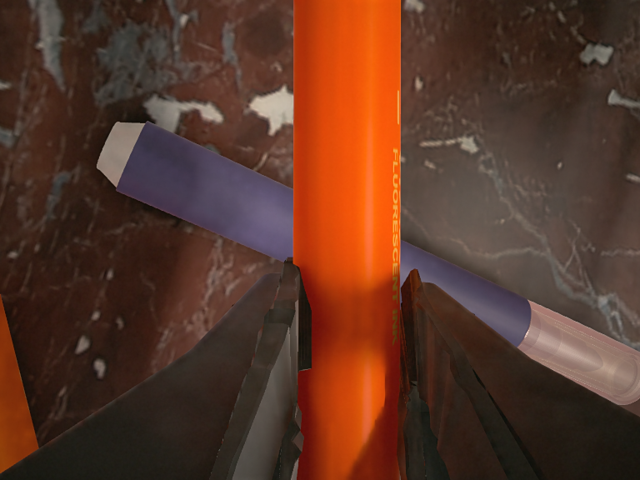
Teleop check — nudging the hand 3 centimeters forward, would it still be short of the purple pen near [222, 182]? Return JSON. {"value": true}
The gripper needs to line up with the purple pen near [222, 182]; what side-to-side move does that take (cm)? Return JSON. Use signs: + is right. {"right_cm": -2.3}
